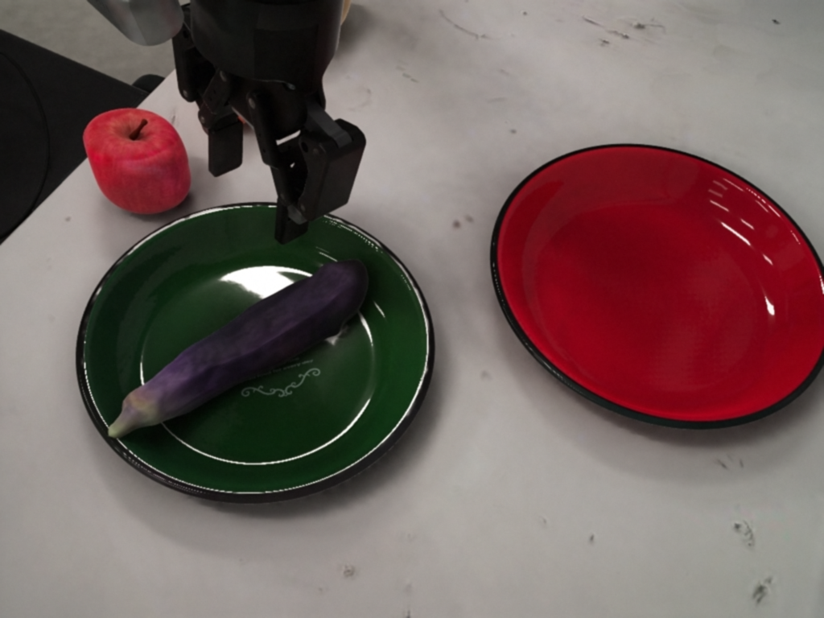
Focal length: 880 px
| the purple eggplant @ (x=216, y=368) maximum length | 0.187m |
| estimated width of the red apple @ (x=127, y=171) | 0.064m |
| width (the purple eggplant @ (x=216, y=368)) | 0.038m |
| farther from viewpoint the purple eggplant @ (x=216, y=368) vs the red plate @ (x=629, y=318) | The red plate |
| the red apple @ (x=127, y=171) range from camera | 0.591m |
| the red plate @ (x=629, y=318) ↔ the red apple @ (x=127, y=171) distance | 0.365m |
